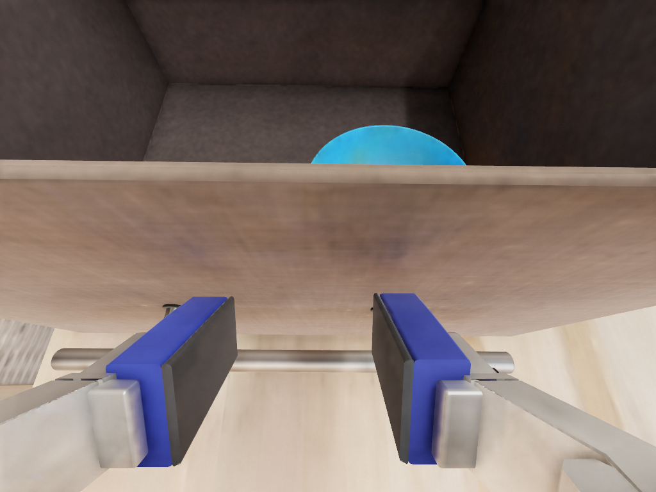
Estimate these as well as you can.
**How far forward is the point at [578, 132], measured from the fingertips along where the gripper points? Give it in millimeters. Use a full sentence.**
The point at [578, 132] lies ahead of the gripper tips, along the gripper axis, by 94 mm.

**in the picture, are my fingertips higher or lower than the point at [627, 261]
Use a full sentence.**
In the picture, the fingertips appear lower than the point at [627, 261].

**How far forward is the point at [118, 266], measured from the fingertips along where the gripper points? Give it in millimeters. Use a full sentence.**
The point at [118, 266] lies ahead of the gripper tips, along the gripper axis, by 5 mm.

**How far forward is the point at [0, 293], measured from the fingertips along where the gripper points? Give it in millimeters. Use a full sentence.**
The point at [0, 293] lies ahead of the gripper tips, along the gripper axis, by 33 mm.

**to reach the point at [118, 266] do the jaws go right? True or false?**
false

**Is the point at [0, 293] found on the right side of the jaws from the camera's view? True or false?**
false

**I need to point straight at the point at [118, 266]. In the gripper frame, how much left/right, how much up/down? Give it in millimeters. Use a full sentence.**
In the tool frame, pointing the fingers straight at the point at [118, 266] calls for a shift of 55 mm left and 16 mm up.

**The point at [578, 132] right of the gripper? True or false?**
true

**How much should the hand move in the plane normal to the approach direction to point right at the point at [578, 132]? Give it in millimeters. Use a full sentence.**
The in-plane displacement from the gripper axis to the point at [578, 132] amounts to 146 mm right and 69 mm up.

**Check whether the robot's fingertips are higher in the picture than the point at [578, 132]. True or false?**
False.

